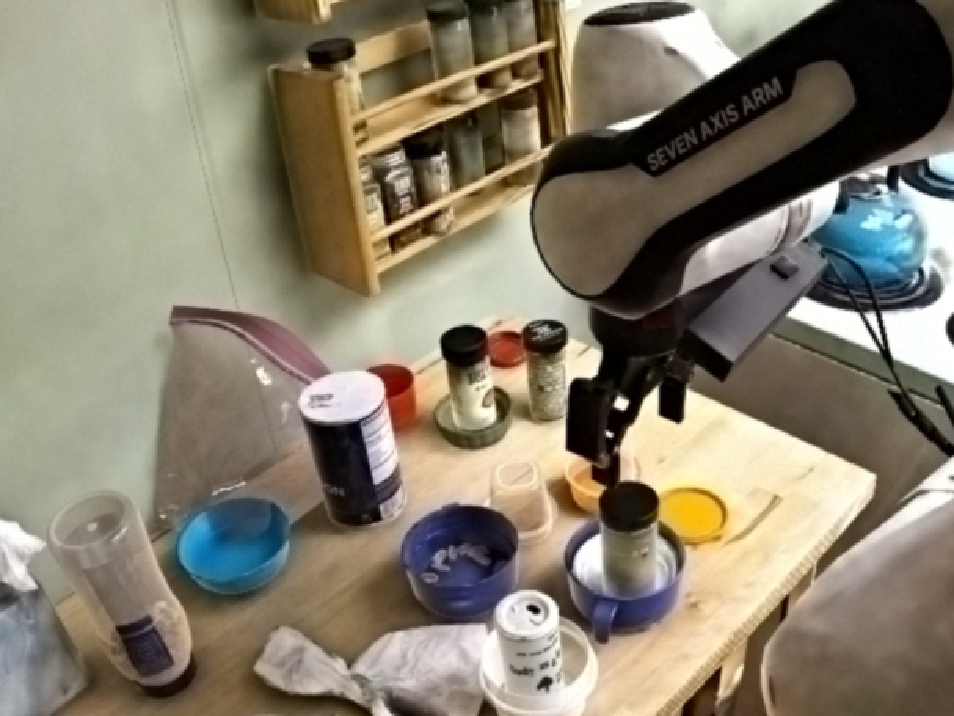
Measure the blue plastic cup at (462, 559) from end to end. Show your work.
Real size ≈ 10.6 cm
Edges: (402, 559), (517, 559)
Apparent size = 517 - 402 = 115 px
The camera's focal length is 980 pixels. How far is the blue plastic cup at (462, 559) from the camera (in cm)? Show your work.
Depth = focal length * real size / apparent size = 980 * 10.6 / 115 = 90.3 cm
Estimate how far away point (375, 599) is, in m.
0.908
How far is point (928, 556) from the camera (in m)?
0.357
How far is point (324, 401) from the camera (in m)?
0.922
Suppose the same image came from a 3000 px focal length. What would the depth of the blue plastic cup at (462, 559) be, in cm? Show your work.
Depth = focal length * real size / apparent size = 3000 * 10.6 / 115 = 276.5 cm
